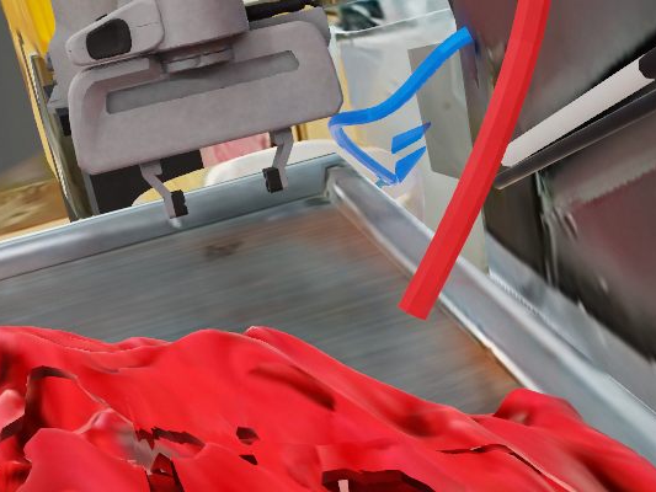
Query: Depth of the blue hose at pixel <409, 86> from the viewer?
Result: The blue hose at pixel <409, 86> sits about 794 millimeters away.
Query: Seen from the camera, which is farther off, the spot at pixel <501, 416> or the spot at pixel <198, 351>?
Result: The spot at pixel <501, 416> is farther.
Query: Tell me how far into the scene the spot at pixel <408, 485> sits, measured from the camera.
Result: The spot at pixel <408, 485> sits about 394 millimeters away.
Query: depth from camera for the spot at pixel <155, 92>
Result: It's 782 millimeters away.
Query: Do you think the spot at pixel <632, 485> or the spot at pixel <170, 20> is closer to the camera?
Result: The spot at pixel <632, 485> sits closer.
Query: Distance of the spot at pixel <75, 7> from the lens?
Result: Around 1291 millimeters.
Query: Estimate how far the blue hose at pixel <409, 86> lies from the spot at pixel <75, 7> in the physical scene.
Result: Around 634 millimeters, point to point.
